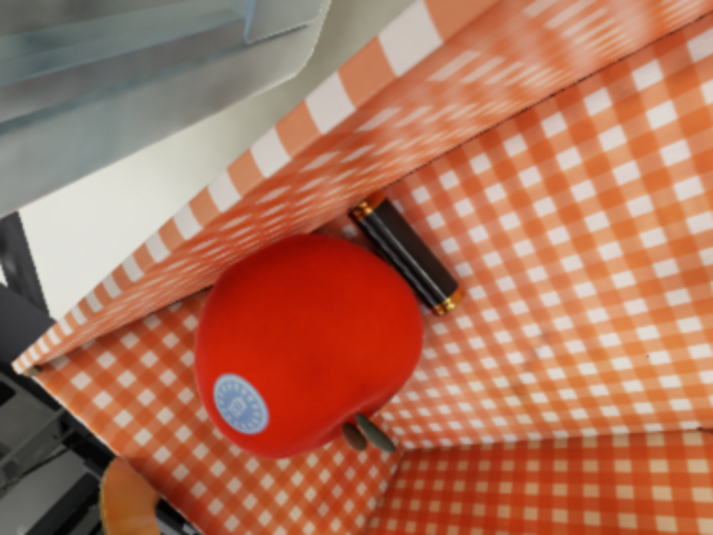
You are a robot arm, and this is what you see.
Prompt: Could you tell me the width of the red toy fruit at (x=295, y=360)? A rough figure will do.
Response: Approx. 0.07m.

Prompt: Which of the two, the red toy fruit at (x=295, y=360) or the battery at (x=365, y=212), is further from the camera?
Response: The battery.

